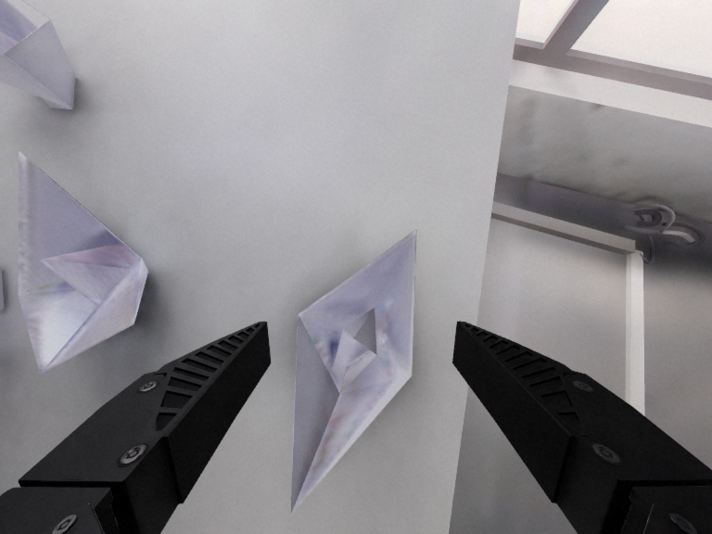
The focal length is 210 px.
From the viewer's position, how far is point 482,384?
96 mm

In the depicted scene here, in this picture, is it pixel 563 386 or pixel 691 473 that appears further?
pixel 563 386

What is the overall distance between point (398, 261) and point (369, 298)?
44 millimetres

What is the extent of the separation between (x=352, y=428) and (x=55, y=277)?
0.926 ft

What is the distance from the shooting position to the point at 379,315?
194 mm

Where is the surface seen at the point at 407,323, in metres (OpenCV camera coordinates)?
(0.040, 0.043, 0.162)

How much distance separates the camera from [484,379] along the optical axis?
0.309 feet

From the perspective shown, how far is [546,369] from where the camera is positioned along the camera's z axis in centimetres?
8.2

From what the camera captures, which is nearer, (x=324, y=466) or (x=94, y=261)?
(x=324, y=466)

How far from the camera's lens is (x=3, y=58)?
0.606 feet

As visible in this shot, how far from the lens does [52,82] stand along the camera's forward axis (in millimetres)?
223

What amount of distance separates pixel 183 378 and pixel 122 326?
0.588 ft

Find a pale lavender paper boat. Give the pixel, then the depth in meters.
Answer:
(96, 272), 0.174 meters

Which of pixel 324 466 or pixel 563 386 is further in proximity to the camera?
pixel 324 466

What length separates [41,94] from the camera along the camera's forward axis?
23.0 cm

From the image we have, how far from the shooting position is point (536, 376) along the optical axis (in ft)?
0.259

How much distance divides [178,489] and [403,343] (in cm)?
14.0

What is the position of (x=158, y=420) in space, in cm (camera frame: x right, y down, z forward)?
(-5.9, 4.5, 6.2)
